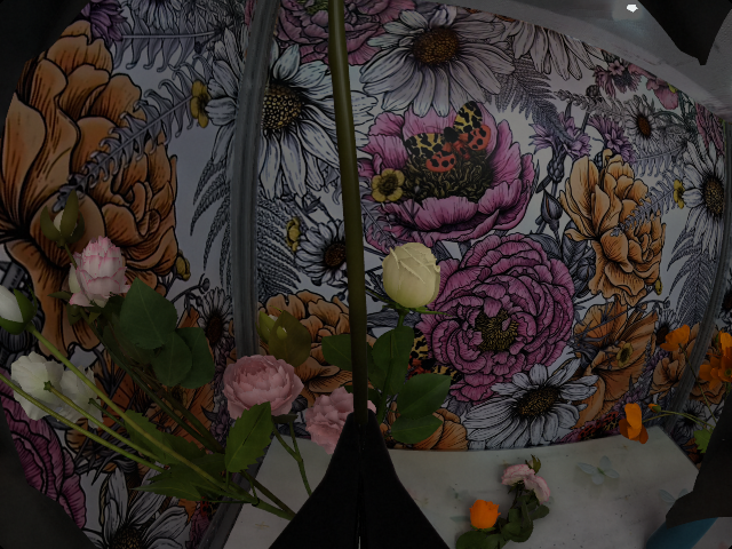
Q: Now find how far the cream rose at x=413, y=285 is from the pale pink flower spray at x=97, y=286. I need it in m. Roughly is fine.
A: roughly 0.23m
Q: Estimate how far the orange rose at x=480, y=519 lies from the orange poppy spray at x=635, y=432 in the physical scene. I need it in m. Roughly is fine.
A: About 0.29m apart.
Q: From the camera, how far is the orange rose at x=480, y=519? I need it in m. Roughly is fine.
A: Depth: 0.39m.
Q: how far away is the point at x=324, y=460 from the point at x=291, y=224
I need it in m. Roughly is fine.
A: Estimated: 0.48m.
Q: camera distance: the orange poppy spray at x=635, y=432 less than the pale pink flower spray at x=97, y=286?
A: No.
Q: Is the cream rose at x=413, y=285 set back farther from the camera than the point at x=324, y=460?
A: No.
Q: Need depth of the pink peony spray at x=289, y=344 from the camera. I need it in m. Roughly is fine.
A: Estimated at 0.29m.
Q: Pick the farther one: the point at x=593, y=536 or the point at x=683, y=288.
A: The point at x=683, y=288 is deeper.
